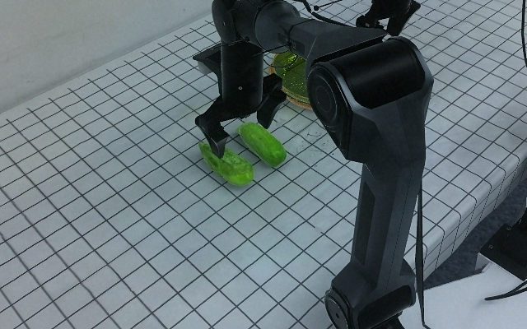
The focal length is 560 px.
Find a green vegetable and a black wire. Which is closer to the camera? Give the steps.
Green vegetable: pixel (249, 134), depth ≈ 102.1 cm
Black wire: pixel (515, 289), depth ≈ 81.5 cm
Comparison: 81.5 < 102.1
Closer: black wire
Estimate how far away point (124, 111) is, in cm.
114.2
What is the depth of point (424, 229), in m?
0.907
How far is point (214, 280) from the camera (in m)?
0.852
